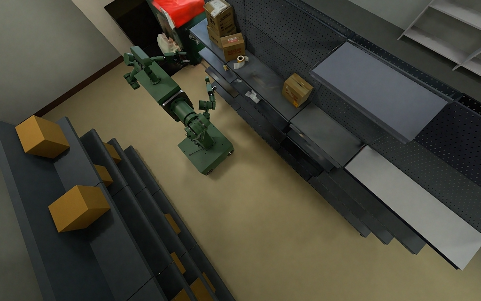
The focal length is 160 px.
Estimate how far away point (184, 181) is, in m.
2.407
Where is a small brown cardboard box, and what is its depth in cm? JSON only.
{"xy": [229, 46], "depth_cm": 150.6}
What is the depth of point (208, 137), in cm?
198.0
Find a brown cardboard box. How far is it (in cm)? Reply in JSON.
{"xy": [217, 18], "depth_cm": 141.2}
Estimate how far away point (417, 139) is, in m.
0.972
